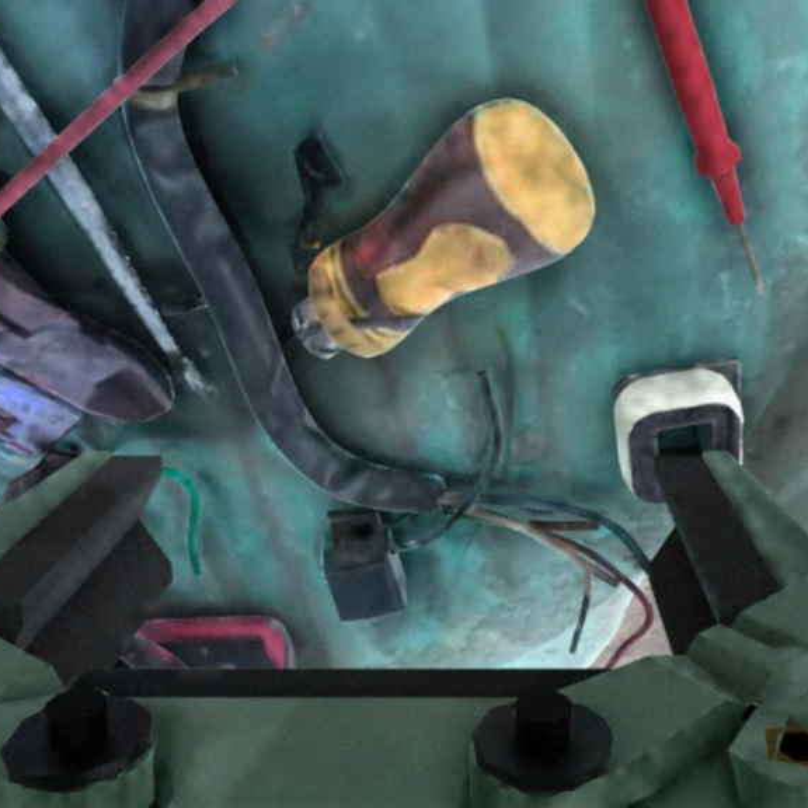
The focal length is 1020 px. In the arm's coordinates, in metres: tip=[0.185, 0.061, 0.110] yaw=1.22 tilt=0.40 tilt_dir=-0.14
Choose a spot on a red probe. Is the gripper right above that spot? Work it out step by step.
Red probe: at (676, 35)
Going straight down, the gripper lands at: (409, 309)
Error right in the image ~ 0.056 m
Error up in the image ~ 0.051 m
Image right, in the arm's axes = (cos(yaw), sin(yaw)) = (cos(1.22), sin(1.22)) = (0.344, 0.939)
Image up, in the arm's axes = (-sin(yaw), cos(yaw)) = (-0.939, 0.344)
Move = error right * image right + error up * image up = 0.056 * (0.344, 0.939) + 0.051 * (-0.939, 0.344) = (-0.029, 0.070) m
New position = tip + move = (0.185, 0.061) + (-0.029, 0.070) = (0.156, 0.131) m
Distance to move = sqrt((-0.029)**2 + 0.070**2) = 0.076 m
Lined up (within 0.02 m)? 0.076 >= 0.02, so no
